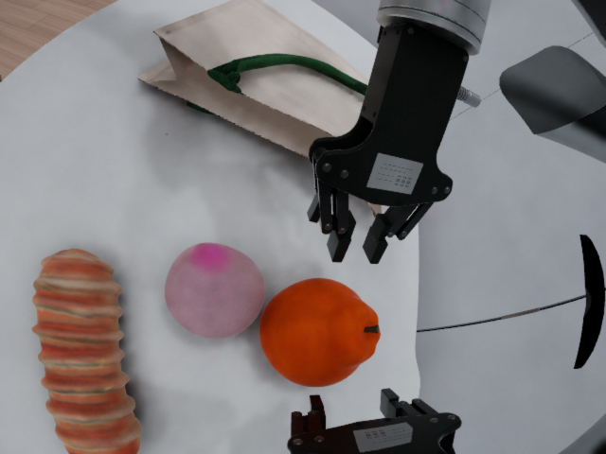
The beige handbag seen at (280,61) and the orange striped bread seen at (83,360) differ in depth, and the closer of them is the orange striped bread.
Straight-line distance, pixel (521,255) to the red orange round fruit seen at (311,341): 11.0 inches.
Relative to the camera, the pink round toy seen at (201,294) sits at a depth of 5.4 inches.
The distance of the pink round toy seen at (201,294) from the orange striped bread seen at (83,360) is about 3.2 inches.
The straight-line distance between pixel (566,337) and the beige handbag seen at (280,61) is 16.2 inches.
Pixel (59,180) and pixel (287,335) sit about 8.3 inches from each other.
The distance between the lens and the red orange round fruit seen at (311,341) is 6.2 inches.
The z-distance from the camera to pixel (287,335) is 6.3 inches.
